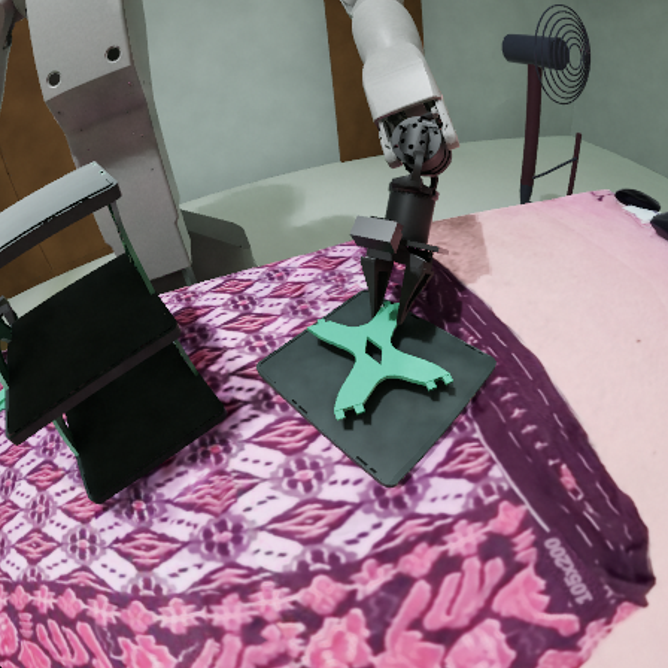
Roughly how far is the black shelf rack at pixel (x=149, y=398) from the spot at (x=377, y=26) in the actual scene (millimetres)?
607 millimetres

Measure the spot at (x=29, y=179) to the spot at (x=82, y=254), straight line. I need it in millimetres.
622 millimetres

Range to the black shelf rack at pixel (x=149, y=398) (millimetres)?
397 millimetres

